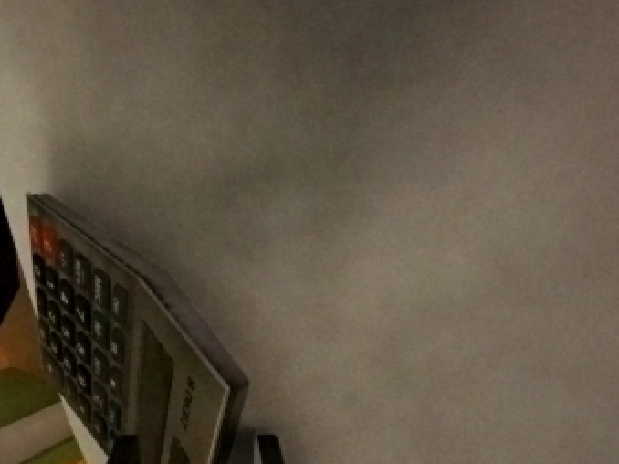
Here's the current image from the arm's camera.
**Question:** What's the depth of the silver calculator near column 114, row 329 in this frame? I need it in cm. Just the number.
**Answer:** 12.0

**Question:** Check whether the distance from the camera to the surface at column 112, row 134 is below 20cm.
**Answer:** Yes

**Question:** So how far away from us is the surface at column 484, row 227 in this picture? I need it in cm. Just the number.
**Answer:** 8.1

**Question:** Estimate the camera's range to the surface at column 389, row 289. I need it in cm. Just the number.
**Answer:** 9.0

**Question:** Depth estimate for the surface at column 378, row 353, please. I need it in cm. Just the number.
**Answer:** 9.3

